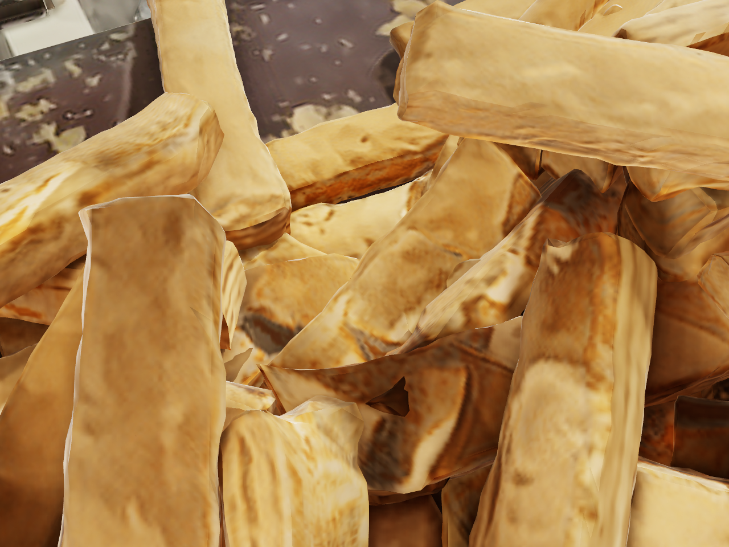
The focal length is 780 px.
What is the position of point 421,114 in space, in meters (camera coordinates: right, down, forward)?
(0.015, -0.043, 0.211)

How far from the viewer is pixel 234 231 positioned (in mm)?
283

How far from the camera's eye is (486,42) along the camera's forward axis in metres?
0.209

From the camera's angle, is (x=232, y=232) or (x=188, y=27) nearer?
(x=232, y=232)

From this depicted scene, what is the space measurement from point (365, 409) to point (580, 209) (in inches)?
4.28

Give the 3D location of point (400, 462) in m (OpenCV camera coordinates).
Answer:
(0.010, 0.053, 0.220)

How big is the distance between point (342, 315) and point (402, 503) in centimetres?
6.4

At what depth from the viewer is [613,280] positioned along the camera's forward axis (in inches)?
7.88

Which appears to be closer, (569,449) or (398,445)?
(569,449)

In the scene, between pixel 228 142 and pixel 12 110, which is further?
pixel 12 110

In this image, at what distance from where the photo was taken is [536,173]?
0.291m

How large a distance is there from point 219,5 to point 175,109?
120mm

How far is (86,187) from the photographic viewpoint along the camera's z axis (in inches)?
9.64

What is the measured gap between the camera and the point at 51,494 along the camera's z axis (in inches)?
7.93

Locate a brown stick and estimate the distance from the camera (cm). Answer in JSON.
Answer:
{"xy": [121, 374], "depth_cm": 18.2}

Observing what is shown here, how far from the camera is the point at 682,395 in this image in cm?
23.2

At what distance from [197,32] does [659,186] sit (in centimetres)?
21.6

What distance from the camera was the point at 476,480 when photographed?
235 mm
